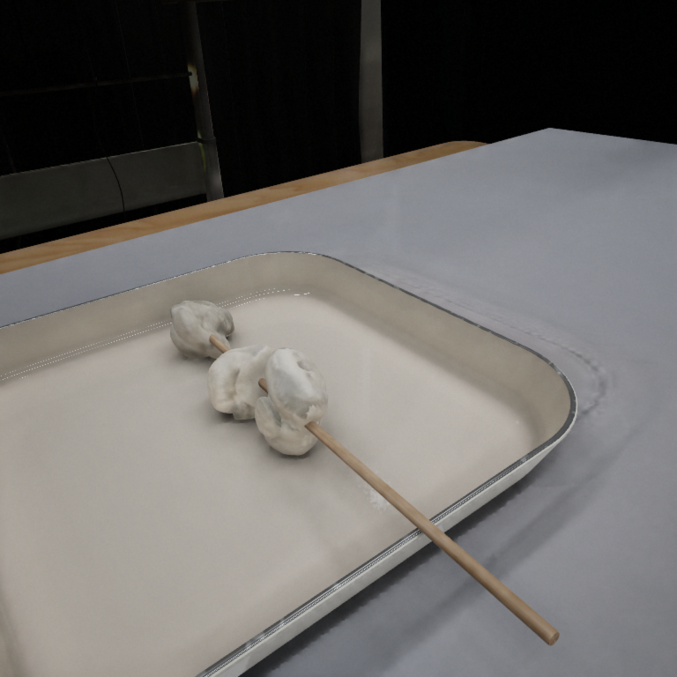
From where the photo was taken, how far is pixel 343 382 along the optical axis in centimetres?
18.8

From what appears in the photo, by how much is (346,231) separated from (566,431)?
0.205 m

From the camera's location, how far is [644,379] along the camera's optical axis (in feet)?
0.619

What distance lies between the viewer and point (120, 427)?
17.1 cm

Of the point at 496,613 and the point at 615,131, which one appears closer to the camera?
the point at 496,613

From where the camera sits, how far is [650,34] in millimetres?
1166

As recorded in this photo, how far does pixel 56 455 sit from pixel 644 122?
138.4cm

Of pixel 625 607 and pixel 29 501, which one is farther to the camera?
pixel 29 501

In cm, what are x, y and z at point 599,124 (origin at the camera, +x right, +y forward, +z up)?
(58.4, 131.9, 47.8)

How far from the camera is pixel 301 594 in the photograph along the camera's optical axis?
0.121 meters

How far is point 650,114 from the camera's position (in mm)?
1224

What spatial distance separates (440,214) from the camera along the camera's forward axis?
1.113 feet

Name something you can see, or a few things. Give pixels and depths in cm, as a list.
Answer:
- tan wooden skewer (545, 629): 9.0 cm

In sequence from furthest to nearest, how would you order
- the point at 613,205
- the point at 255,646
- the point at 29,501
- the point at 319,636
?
the point at 613,205
the point at 29,501
the point at 319,636
the point at 255,646

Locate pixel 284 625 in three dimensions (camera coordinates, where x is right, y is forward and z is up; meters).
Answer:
(-0.009, 0.098, -0.048)

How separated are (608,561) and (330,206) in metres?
0.273

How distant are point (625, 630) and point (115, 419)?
14.0 cm

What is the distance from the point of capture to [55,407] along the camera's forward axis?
18.2cm
